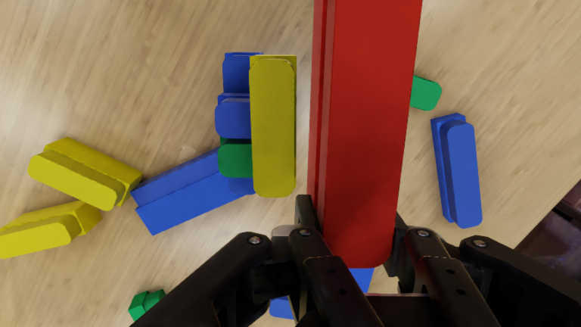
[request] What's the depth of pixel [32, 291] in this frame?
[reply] 47.3 cm
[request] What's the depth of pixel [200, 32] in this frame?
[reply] 36.6 cm
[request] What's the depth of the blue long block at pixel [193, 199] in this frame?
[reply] 39.3 cm
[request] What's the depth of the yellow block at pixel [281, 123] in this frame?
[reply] 22.2 cm
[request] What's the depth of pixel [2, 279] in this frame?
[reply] 46.7 cm
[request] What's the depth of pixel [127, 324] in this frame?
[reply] 49.1 cm
